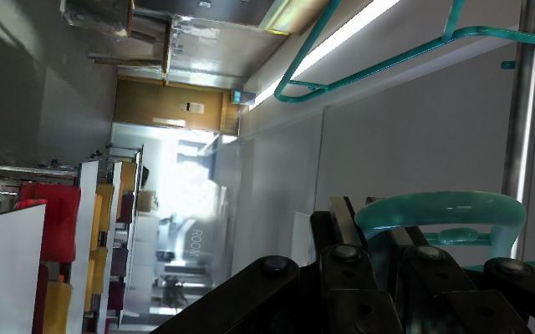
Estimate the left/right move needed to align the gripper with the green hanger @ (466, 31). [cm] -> right 14.6
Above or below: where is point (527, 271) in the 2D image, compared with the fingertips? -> below
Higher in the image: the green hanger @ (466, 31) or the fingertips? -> the green hanger @ (466, 31)
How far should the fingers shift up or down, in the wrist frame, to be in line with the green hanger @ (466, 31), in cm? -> up 4.3
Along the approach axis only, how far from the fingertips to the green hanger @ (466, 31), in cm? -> 29.1
